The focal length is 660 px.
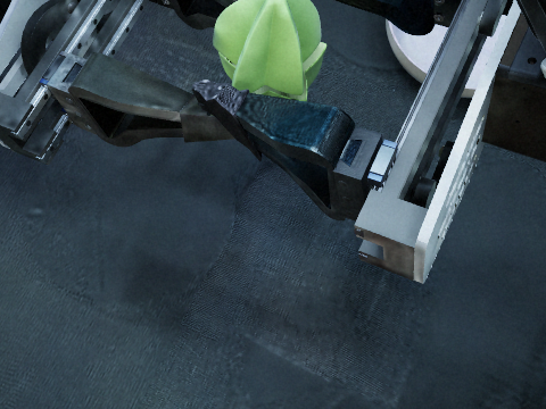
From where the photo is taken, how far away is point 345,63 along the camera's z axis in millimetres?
483

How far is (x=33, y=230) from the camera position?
0.44m

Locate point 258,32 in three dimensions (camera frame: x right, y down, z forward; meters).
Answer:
(-0.006, -0.068, 0.261)

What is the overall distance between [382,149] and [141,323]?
0.24 metres

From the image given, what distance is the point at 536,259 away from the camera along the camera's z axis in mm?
434

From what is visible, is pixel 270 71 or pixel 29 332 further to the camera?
pixel 29 332

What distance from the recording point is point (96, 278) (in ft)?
1.40

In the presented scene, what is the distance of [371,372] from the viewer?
0.41 metres

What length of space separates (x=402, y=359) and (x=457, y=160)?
231 millimetres

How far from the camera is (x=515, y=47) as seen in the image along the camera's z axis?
21.7 centimetres

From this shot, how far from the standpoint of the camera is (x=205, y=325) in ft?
1.37

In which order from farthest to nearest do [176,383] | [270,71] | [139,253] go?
[139,253], [176,383], [270,71]

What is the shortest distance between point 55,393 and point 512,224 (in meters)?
0.31

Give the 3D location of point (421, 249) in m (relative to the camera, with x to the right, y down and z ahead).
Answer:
(0.048, 0.014, 0.210)

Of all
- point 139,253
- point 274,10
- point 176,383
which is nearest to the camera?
point 274,10

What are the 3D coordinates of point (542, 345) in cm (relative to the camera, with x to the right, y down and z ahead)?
(17.2, 9.0, 41.5)

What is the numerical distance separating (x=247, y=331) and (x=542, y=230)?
20.9cm

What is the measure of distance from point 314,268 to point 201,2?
181 millimetres

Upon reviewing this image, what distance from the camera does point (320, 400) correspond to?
403mm

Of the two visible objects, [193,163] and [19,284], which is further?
[193,163]

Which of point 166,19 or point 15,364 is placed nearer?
point 15,364

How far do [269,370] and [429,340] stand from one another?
0.339 feet

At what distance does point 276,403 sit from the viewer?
1.321 feet
